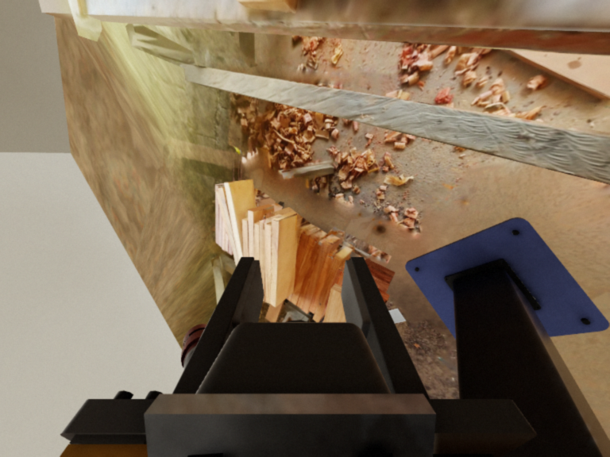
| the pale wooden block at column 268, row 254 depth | 19.7 inches |
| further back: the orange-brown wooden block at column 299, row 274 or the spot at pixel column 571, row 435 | the orange-brown wooden block at column 299, row 274 |
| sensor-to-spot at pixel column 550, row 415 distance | 12.1 inches |
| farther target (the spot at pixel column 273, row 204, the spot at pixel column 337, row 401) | the spot at pixel column 273, row 204 |
